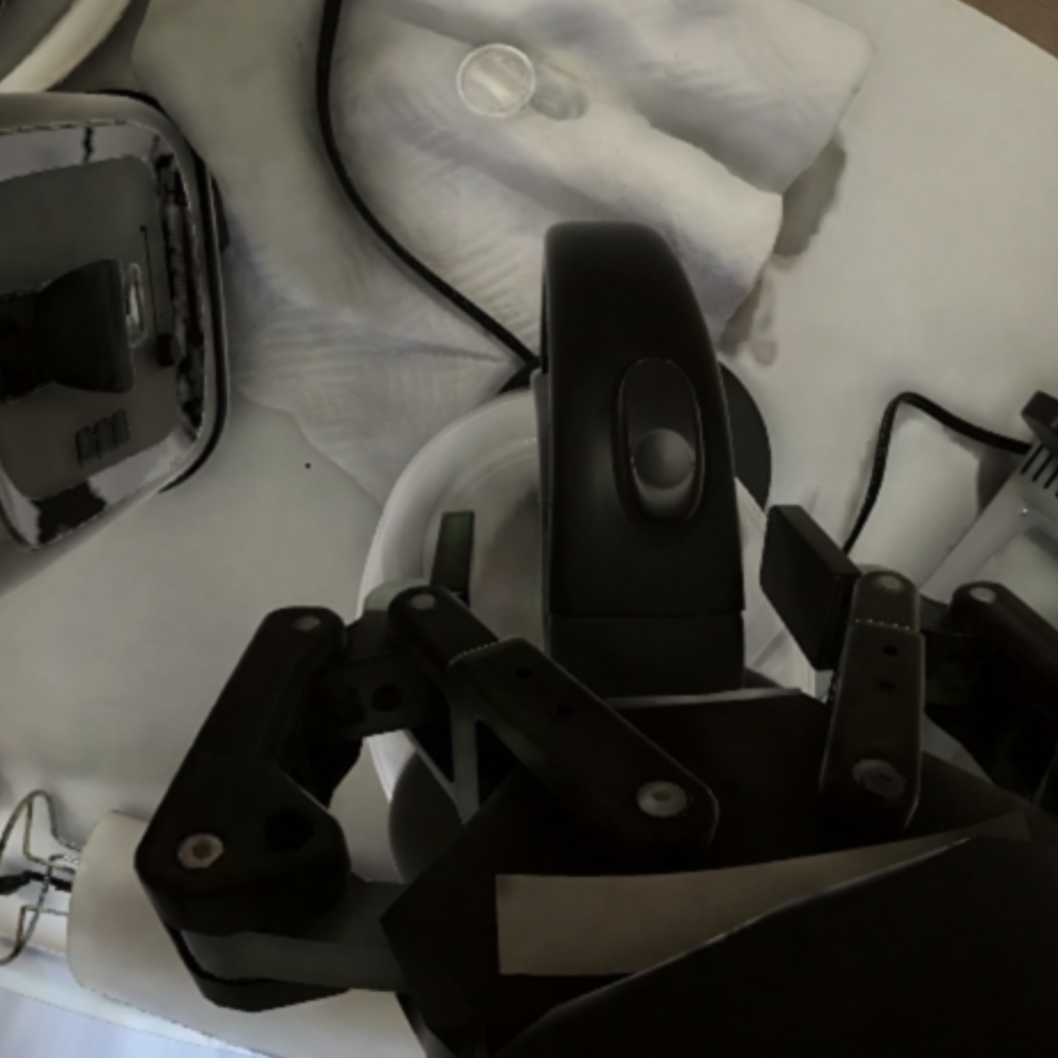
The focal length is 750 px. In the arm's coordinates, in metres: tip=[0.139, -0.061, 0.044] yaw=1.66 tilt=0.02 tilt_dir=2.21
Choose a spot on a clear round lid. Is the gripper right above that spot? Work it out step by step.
Clear round lid: at (510, 88)
Going straight down, the gripper lands at: (611, 520)
Error right in the image: about -0.016 m
Error up in the image: about 0.124 m
Image right, in the arm's axes = (cos(yaw), sin(yaw)) = (cos(1.66), sin(1.66)) = (-0.089, 0.996)
Image up, in the arm's axes = (-sin(yaw), cos(yaw)) = (-0.996, -0.089)
Move = error right * image right + error up * image up = -0.016 * (-0.089, 0.996) + 0.124 * (-0.996, -0.089) = (-0.122, -0.027) m
Target = tip + move = (0.139, -0.061) + (-0.122, -0.027) = (0.017, -0.088) m
Distance to move = sqrt((-0.122)^2 + (-0.027)^2) = 0.125 m
Lined up (within 0.02 m)? 0.125 >= 0.02, so no
